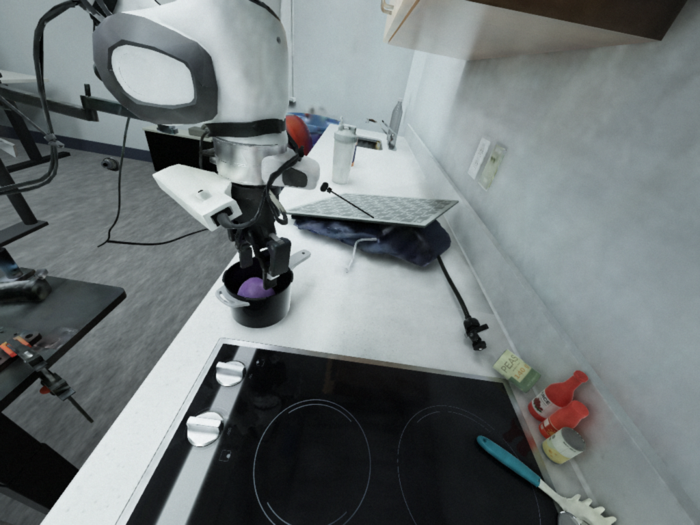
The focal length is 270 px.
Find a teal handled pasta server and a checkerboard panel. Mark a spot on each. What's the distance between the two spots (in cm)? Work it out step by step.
Teal handled pasta server: pixel (591, 517), depth ≈ 32.6 cm
Checkerboard panel: pixel (400, 211), depth ≈ 76.6 cm
Gap in the image plane ≈ 47.9 cm
Depth gap = 76.6 - 32.6 = 44.0 cm
Total distance = sqrt(gap in the image plane^2 + depth gap^2) = sqrt(47.9^2 + 44.0^2) = 65.0 cm
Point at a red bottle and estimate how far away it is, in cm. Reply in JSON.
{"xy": [575, 413], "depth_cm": 35.6}
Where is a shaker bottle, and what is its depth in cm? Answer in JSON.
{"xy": [342, 163], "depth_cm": 105.2}
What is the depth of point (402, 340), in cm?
50.5
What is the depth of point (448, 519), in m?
0.303
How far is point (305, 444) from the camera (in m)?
0.340
